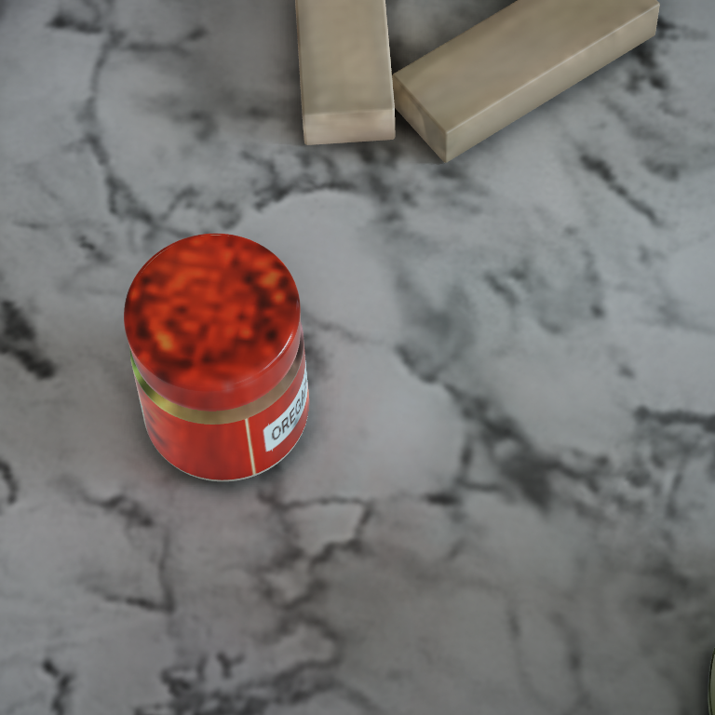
Q1. Tell me the distance from the viewpoint to the wooden block located at (511, 74). In inches, please.
A1. 23.6 inches

Q2. Estimate how far from the lens the spot at pixel (279, 428) is. In inches, please.
A2. 21.3 inches

Q3. Need depth of the spot at pixel (11, 476) from the camera. In inches, please.
A3. 22.0 inches

Q4. distance camera the spot at pixel (398, 170)
In inches, please.
A4. 23.7 inches

Q5. Could you estimate how far the spot at pixel (380, 243) is from the camera in inches?
A5. 23.3 inches

Q6. Kindly provide the distance between the wooden block located at (511, 74) and the spot at pixel (279, 428). In inches, please.
A6. 5.1 inches

